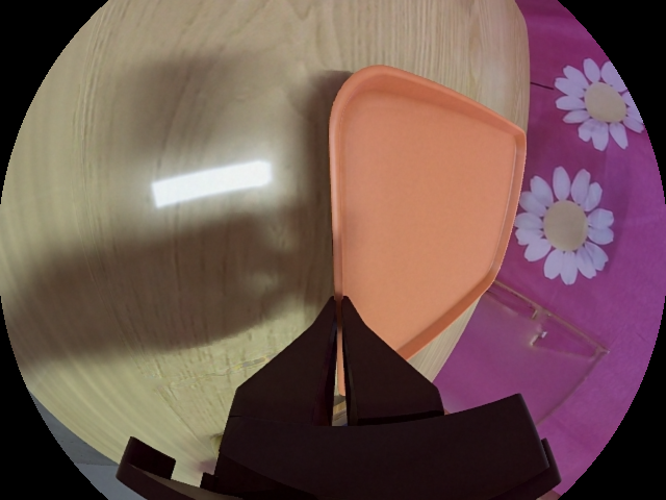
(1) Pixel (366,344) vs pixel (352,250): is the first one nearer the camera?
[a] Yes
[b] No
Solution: [a] Yes
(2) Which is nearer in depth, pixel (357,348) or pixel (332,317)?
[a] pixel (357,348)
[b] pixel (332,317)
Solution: [a] pixel (357,348)
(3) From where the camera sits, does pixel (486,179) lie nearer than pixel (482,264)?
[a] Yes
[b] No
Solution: [a] Yes
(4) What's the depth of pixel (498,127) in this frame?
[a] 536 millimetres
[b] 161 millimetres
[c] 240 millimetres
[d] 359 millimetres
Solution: [b] 161 millimetres
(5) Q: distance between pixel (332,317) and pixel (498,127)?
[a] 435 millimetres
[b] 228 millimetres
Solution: [b] 228 millimetres
